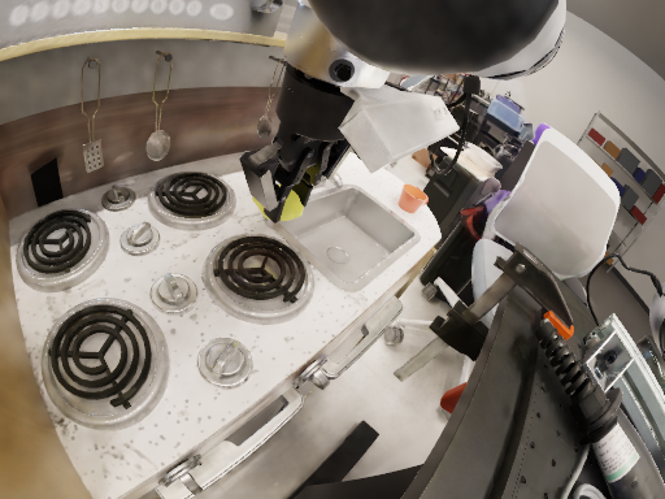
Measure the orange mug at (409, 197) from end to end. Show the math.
Real span ≈ 5.3 cm
Opposite edges: (401, 189), (420, 207)
Span in pixels = sqrt((420 - 401)^2 + (207 - 189)^2) = 26 px
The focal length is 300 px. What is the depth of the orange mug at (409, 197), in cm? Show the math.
Distance from the camera = focal length * real span / span in pixels = 300 * 5.3 / 26 = 61.2 cm
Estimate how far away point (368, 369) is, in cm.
93.5
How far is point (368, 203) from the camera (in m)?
0.586
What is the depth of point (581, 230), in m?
0.804
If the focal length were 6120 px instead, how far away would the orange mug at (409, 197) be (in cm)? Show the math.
Distance from the camera = focal length * real span / span in pixels = 6120 * 5.3 / 26 = 1247.5 cm
